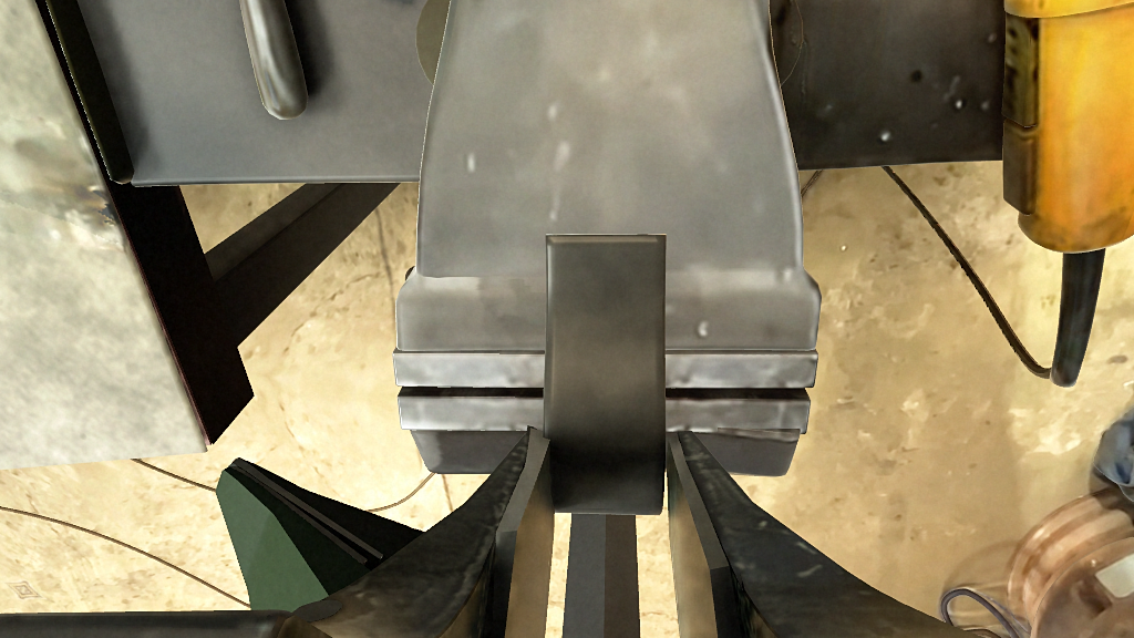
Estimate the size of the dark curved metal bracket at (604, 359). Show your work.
Real size: about 5.2 cm
Edges: (603, 513), (605, 233)
Apparent size = sqrt((605 - 603)^2 + (513 - 233)^2) = 280 px
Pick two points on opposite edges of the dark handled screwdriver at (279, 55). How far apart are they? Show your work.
Real size: about 2.0 cm
Edges: (252, 62), (297, 52)
Apparent size = sqrt((297 - 252)^2 + (62 - 52)^2) = 46 px
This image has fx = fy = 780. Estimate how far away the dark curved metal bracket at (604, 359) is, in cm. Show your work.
Distance = focal length * real size / apparent size = 780 * 5.2 / 280 = 14.5 cm
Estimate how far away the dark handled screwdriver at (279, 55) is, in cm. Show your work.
Distance = focal length * real size / apparent size = 780 * 2.0 / 46 = 33.9 cm
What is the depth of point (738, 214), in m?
0.215
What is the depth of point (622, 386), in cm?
14.0
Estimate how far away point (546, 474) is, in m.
0.132
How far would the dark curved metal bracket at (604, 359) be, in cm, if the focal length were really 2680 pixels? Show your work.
Distance = focal length * real size / apparent size = 2680 * 5.2 / 280 = 49.8 cm
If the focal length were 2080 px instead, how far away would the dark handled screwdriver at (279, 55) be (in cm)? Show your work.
Distance = focal length * real size / apparent size = 2080 * 2.0 / 46 = 90.4 cm
